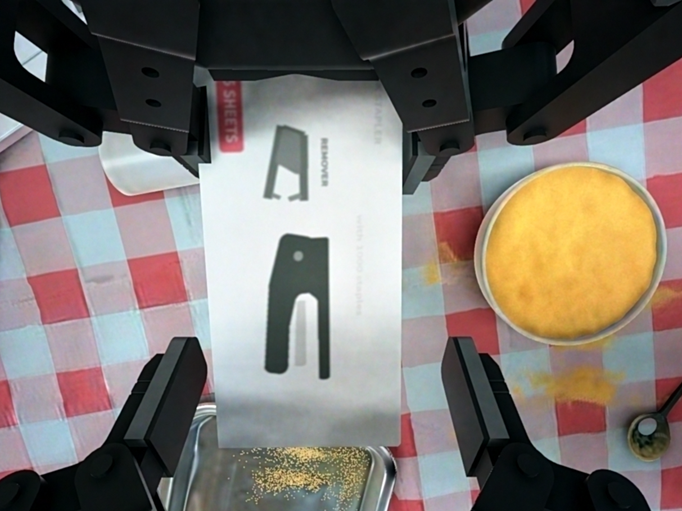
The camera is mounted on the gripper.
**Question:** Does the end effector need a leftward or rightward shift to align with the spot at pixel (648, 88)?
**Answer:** right

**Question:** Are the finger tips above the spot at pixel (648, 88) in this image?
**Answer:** No

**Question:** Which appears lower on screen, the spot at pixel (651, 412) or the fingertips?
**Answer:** The spot at pixel (651, 412)

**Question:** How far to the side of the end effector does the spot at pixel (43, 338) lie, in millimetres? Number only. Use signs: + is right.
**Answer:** -232

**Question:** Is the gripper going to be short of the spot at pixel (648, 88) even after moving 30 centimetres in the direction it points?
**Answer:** No

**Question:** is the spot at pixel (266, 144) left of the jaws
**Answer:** Yes

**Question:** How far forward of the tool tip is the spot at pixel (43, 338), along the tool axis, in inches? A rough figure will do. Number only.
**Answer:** 4

